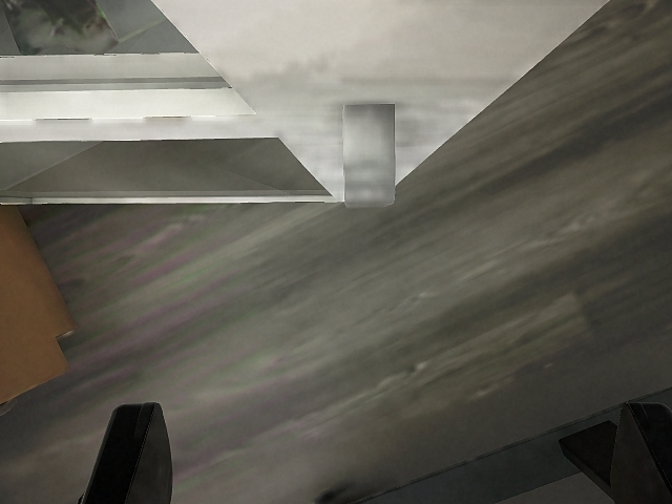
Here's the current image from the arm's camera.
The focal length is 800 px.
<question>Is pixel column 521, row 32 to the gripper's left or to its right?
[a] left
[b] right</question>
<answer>[b] right</answer>
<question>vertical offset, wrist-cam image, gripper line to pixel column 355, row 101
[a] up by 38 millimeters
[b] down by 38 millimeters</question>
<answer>[a] up by 38 millimeters</answer>
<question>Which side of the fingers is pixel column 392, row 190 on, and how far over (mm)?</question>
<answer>Right by 5 millimeters</answer>
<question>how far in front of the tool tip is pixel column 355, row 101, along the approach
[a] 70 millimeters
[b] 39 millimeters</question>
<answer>[a] 70 millimeters</answer>
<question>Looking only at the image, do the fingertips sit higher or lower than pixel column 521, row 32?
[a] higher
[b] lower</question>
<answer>[b] lower</answer>
